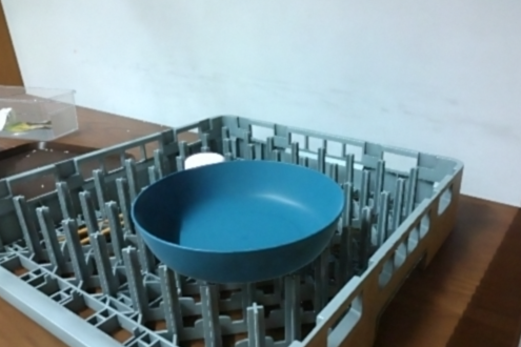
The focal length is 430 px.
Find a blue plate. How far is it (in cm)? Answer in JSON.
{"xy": [182, 210], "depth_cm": 47.1}
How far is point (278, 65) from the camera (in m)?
0.890
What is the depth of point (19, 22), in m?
1.359
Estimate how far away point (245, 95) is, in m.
0.965
